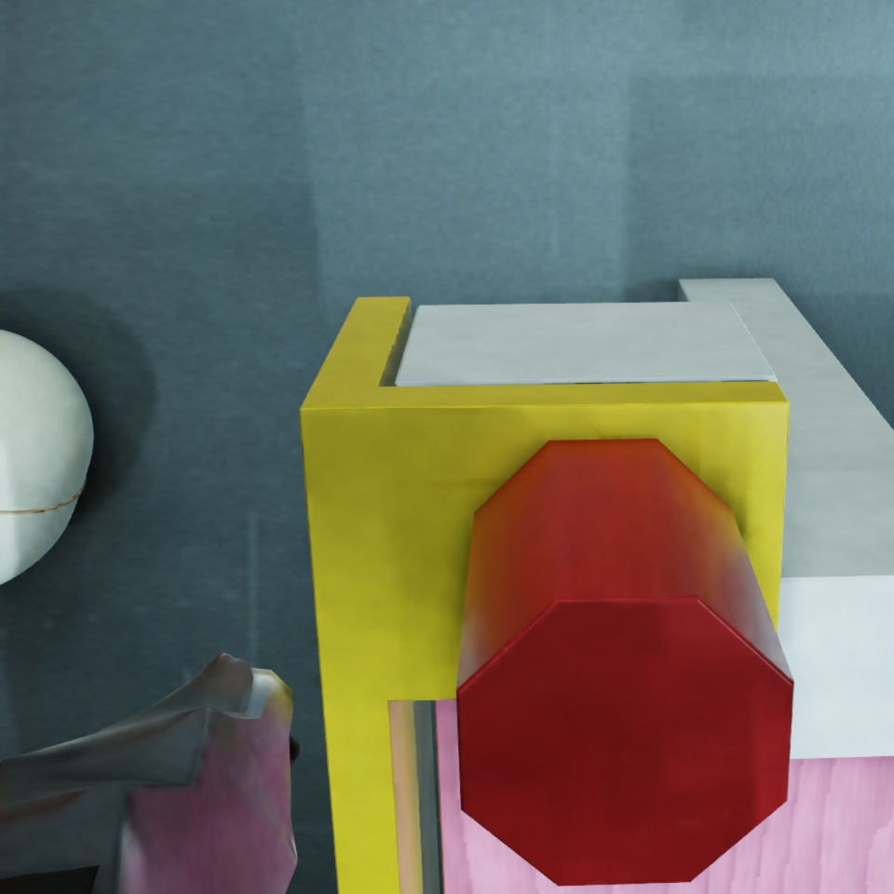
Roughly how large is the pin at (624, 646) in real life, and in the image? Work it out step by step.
True span ≈ 3.5 cm
Opposite edges: (621, 438), (628, 884)
Span in pixels = sqrt((628 - 621)^2 + (884 - 438)^2) = 446 px
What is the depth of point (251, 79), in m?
0.232
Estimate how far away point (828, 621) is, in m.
0.127
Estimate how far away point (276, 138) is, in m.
0.235
